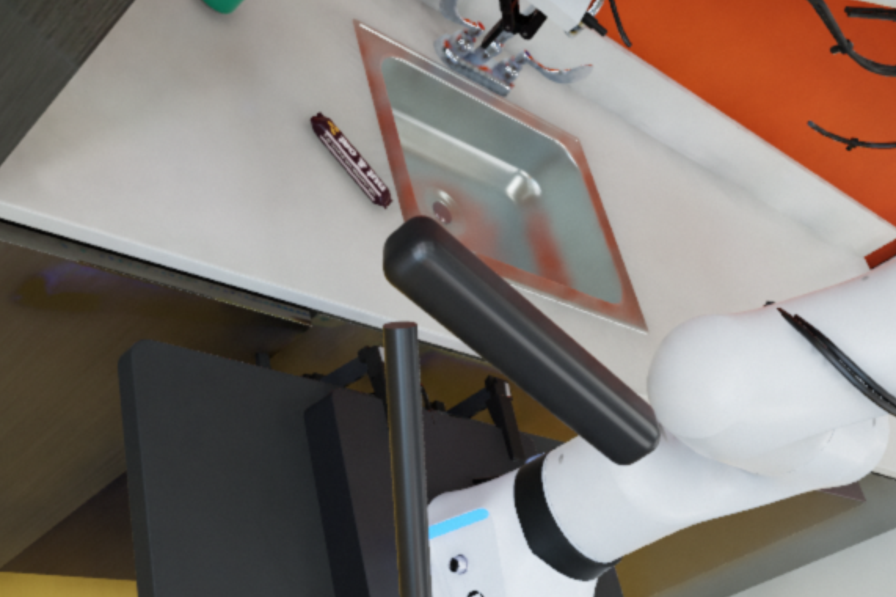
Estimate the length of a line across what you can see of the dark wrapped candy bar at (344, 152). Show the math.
Physical size: about 12.9 cm
Edges: (314, 116), (388, 205)
Apparent size = sqrt((388 - 314)^2 + (205 - 116)^2) = 116 px
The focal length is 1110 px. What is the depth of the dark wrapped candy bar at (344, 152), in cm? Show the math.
Depth = focal length * physical size / apparent size = 1110 * 12.9 / 116 = 123.4 cm
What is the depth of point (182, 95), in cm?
111.5
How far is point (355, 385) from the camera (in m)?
1.30
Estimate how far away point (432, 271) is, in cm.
47.6
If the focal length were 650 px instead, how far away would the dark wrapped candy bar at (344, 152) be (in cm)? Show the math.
Depth = focal length * physical size / apparent size = 650 * 12.9 / 116 = 72.3 cm
